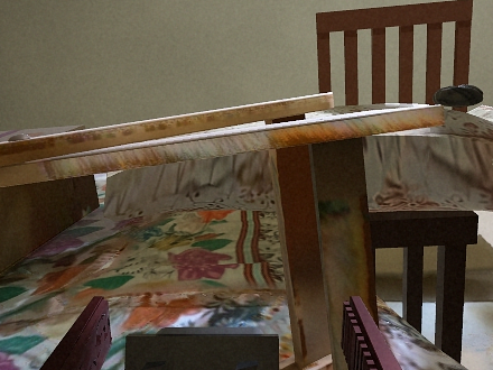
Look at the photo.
You're looking through the wrist camera. How would you move to aim straight at the brown wooden folding stand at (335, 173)? Use a full sentence.
Answer:
The sideways and vertical offset from the gripper's axis to the brown wooden folding stand is 7.4 cm to the right and 1.8 cm up.
To center the gripper's aim on the spot at (9, 175), which vertical direction in the camera picture? Use a full sentence.
Answer:
To aim directly at the spot at (9, 175), the end effector must shift, in its own camera frame, up.
From the jaws, how far left or right is the spot at (205, 129)? Use a full sentence.
Answer:
The lateral shift required before the jaws line up with the spot at (205, 129) is 2.6 cm to the left.
In gripper-forward terms, how far away is the spot at (40, 176) from the tips? Use a full sentence.
Answer:
Measured along the approach axis, the fingertips are short of the spot at (40, 176) by 14.0 cm.
Should the end effector go left or right so it's aligned with the spot at (40, 176)? Use a full sentence.
Answer:
For alignment with the spot at (40, 176), the direction of travel is left.
Compute the distance along the gripper's forward axis from the finger tips to the brown wooden folding stand. Use a full sentence.
Answer:
The axial distance from the jaws to the brown wooden folding stand is 16.2 cm.
